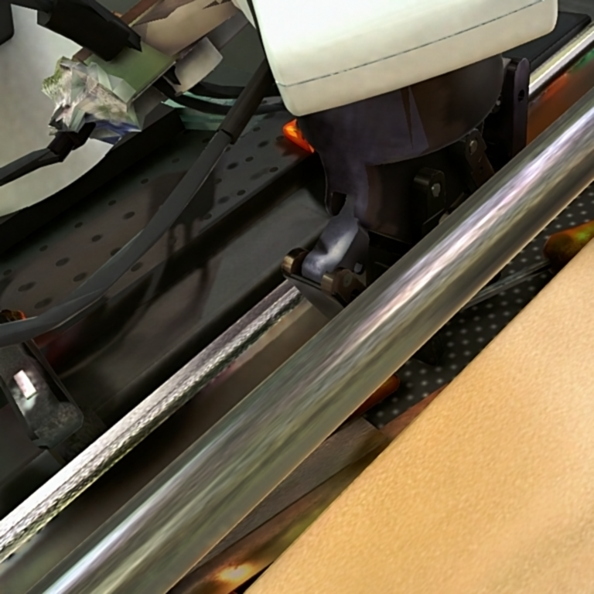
The surface at 480,312 is at a depth of 34.9 centimetres.
As the crow flies, the surface at 154,63 to the surface at 548,586 is 19.9 centimetres.
The surface at 153,432 lies at roughly 28.4 centimetres from the camera.
Along the camera's viewing axis, the surface at 154,63 is 24.7 centimetres out.
From where the picture was taken, the surface at 529,138 is about 38.3 centimetres away.
Of the surface at 331,571 and the surface at 387,110, the shallower in depth is the surface at 331,571.
